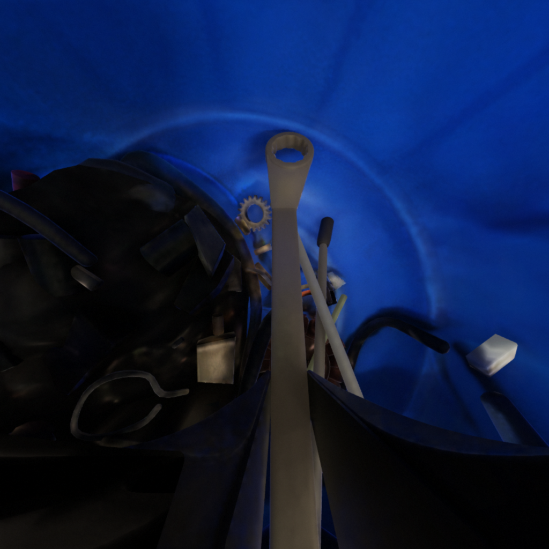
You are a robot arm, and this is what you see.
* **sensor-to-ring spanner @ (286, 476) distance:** 7.9 centimeters
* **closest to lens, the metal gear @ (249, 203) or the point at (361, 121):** the point at (361, 121)
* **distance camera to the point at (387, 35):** 9.1 centimeters
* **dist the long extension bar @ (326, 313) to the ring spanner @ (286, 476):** 10.1 centimeters
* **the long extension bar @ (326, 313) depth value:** 15.2 centimeters
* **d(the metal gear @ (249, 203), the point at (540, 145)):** 21.1 centimeters
